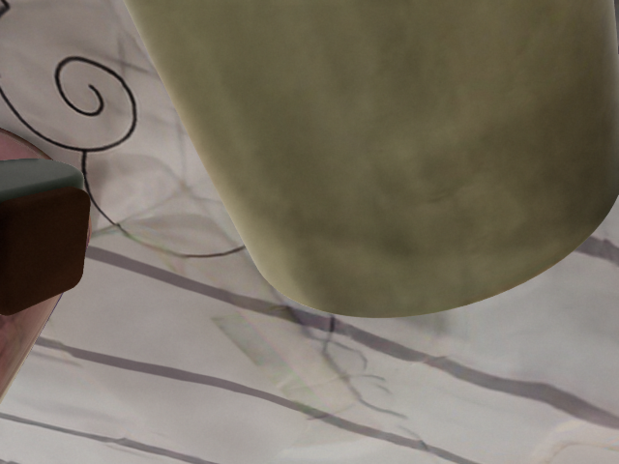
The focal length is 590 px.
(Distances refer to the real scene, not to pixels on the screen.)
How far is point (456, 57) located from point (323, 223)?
0.03 m

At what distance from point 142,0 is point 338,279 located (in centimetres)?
5.2

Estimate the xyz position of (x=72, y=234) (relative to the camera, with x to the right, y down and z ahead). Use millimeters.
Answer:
(-40, 0, 99)

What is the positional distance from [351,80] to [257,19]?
0.01m

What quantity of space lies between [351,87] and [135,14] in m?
0.04

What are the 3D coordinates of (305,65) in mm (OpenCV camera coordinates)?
(-1, -21, 75)

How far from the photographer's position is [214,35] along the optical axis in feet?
0.25

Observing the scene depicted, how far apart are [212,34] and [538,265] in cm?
6.2

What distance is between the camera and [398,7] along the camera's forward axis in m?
0.07

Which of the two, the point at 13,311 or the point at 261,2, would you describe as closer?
the point at 261,2

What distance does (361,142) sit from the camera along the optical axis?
0.265 feet

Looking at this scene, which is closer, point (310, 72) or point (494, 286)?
point (310, 72)

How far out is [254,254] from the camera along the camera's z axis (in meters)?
0.12

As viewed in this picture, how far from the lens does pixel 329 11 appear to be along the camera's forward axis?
0.07 meters

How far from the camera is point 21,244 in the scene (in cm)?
8.9

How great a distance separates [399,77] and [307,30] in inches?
0.52

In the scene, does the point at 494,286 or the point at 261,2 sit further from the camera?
the point at 494,286

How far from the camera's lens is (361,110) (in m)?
0.08

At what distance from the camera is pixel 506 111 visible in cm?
8.0

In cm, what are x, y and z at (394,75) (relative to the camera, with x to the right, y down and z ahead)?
(1.1, -2.0, 7.5)

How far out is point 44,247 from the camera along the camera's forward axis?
0.309ft
